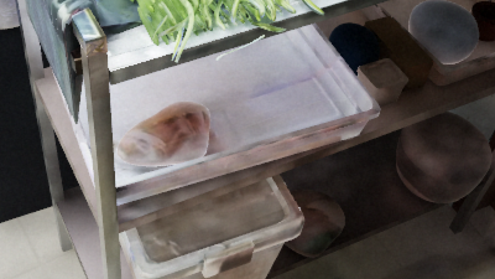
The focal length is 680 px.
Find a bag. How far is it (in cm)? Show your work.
Location: (172, 137)
Edges: (117, 150), (210, 123)
Size in pixels = sqrt((210 - 117)**2 + (150 - 123)**2) = 97 px
True size ~ 16.6 cm
Depth = focal length * true size / size in pixels = 680 * 16.6 / 97 = 116.4 cm
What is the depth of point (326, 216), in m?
1.471
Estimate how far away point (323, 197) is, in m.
1.509
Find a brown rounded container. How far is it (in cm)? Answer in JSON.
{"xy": [441, 172], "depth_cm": 149.0}
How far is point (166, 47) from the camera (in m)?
0.854
